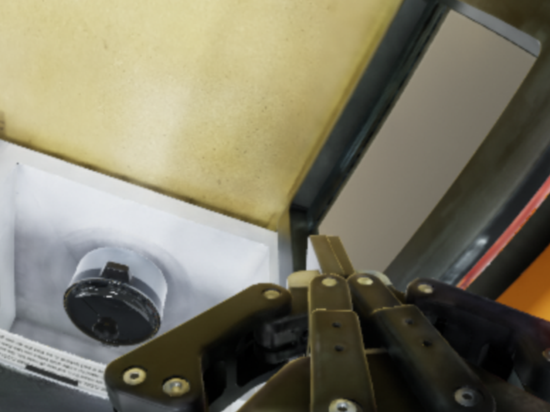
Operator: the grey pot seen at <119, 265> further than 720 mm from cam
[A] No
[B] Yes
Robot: A
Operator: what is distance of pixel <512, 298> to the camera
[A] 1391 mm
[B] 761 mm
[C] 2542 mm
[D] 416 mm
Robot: A
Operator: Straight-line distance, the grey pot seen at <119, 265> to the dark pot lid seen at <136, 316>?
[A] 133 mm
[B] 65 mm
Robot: B
